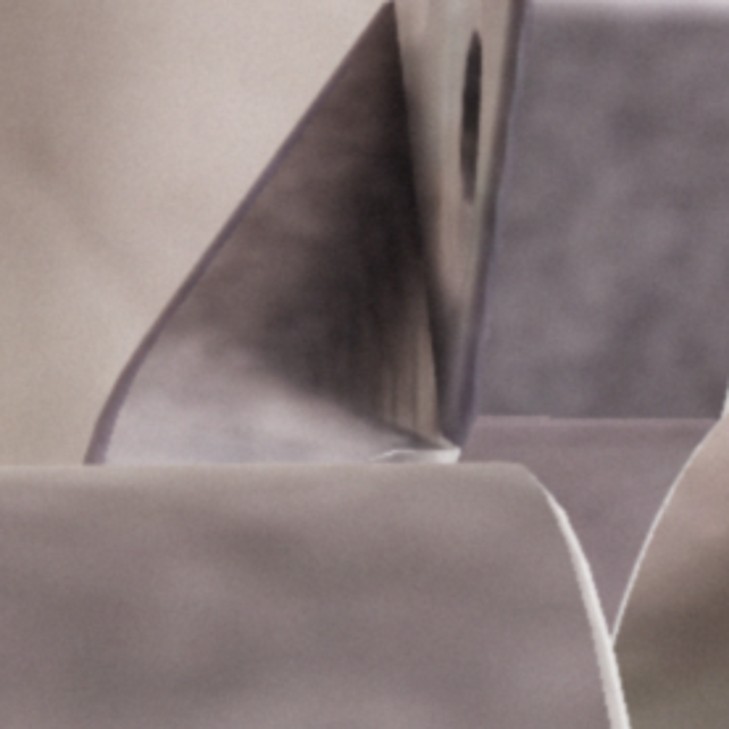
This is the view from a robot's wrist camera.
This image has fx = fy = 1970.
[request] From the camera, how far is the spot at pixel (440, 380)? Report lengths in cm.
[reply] 13.1 centimeters
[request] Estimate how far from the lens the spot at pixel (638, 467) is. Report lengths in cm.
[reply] 13.2 centimeters
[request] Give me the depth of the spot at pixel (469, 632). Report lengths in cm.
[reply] 4.7 centimeters
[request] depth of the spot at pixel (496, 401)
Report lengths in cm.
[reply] 12.2 centimeters
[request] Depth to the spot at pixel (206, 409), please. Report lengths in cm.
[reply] 13.1 centimeters
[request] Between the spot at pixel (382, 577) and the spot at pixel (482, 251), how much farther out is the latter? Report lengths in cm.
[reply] 6.7 centimeters
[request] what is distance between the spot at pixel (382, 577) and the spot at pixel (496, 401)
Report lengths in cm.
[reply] 7.3 centimeters
